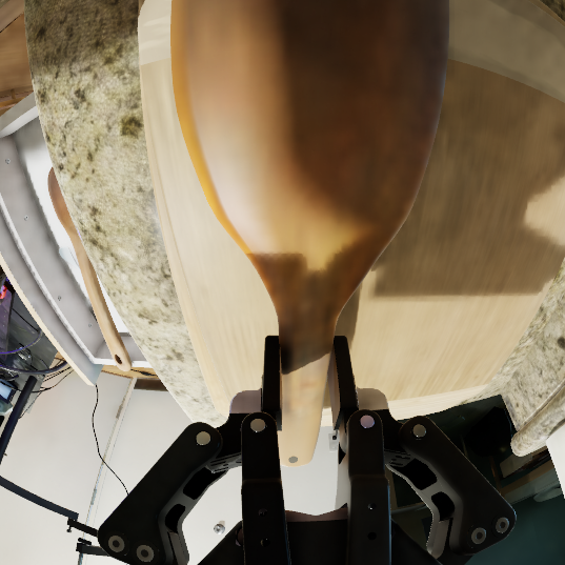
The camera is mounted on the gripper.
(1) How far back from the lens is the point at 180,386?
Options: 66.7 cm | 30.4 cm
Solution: 30.4 cm
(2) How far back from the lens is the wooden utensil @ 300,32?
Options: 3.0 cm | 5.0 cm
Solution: 5.0 cm
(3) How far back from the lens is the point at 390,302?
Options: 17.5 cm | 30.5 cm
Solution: 17.5 cm
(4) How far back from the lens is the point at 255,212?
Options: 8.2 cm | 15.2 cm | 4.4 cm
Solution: 8.2 cm
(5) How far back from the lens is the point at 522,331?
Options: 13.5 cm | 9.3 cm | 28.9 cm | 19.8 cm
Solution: 19.8 cm
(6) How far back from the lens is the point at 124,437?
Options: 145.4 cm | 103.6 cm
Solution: 145.4 cm
